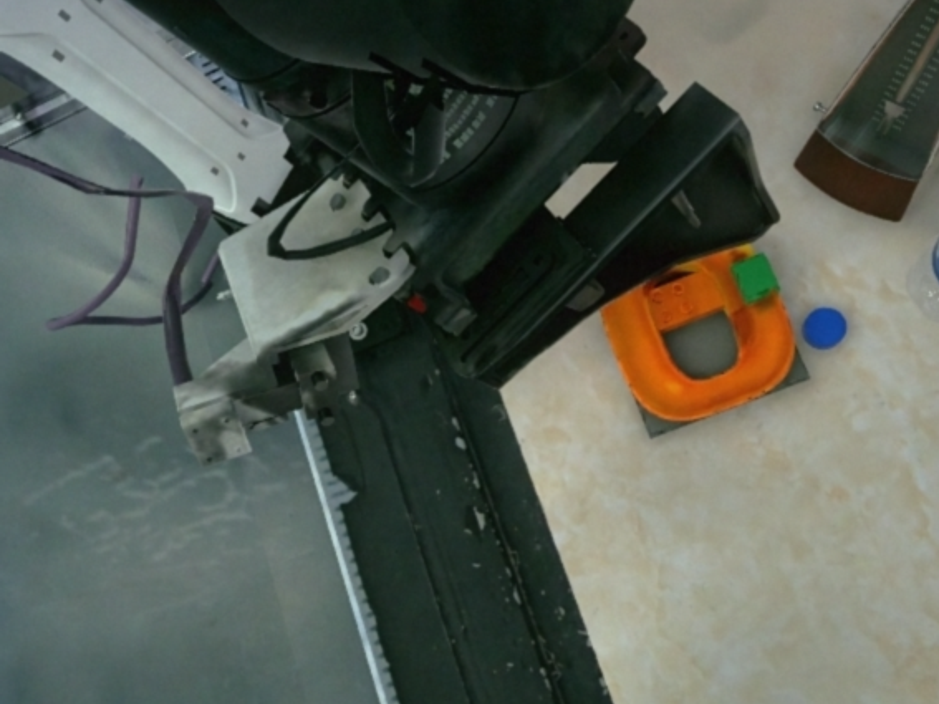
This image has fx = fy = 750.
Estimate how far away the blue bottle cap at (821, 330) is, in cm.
54.5
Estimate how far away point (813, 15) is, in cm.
61.7
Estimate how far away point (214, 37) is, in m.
0.153
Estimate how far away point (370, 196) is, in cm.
23.6
